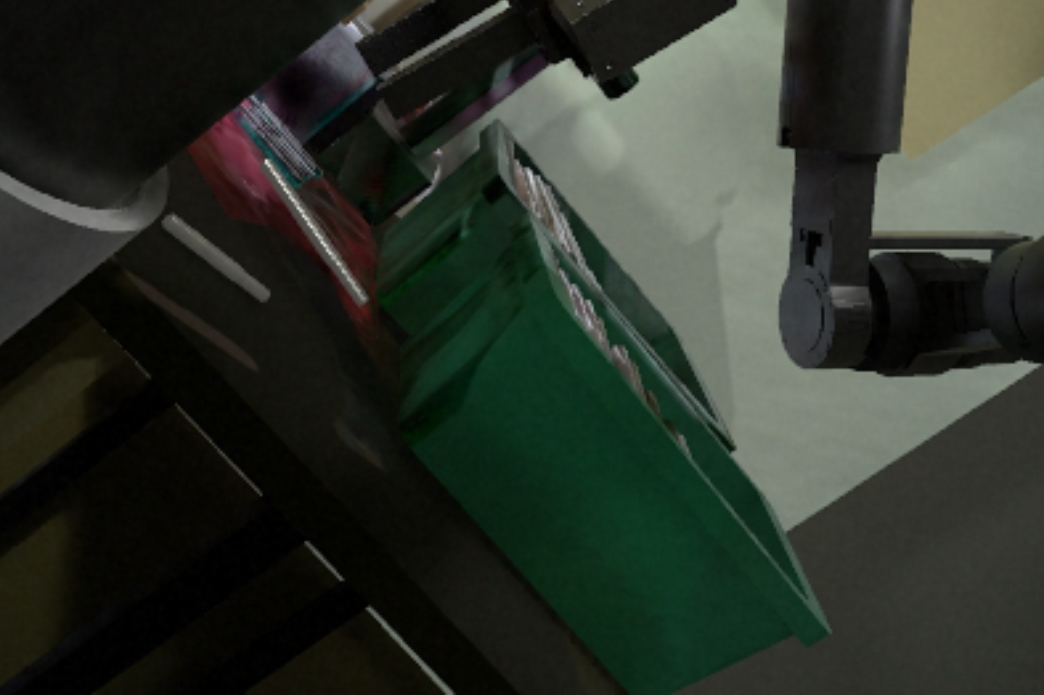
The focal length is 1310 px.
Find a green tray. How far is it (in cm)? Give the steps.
Pixel: (597, 502)
Edge pixels: (448, 302), (742, 660)
Size in the image = sqrt((742 - 448)^2 + (660 - 302)^2) = 463 px
Actual size: about 31.2 cm
Distance from the camera = focal length * actual size / size in the image = 1310 * 31.2 / 463 = 88.3 cm
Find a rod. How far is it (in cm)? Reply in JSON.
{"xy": [213, 258], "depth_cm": 75.6}
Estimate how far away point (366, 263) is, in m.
1.031
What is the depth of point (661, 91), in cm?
118.8
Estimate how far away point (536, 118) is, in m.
1.194
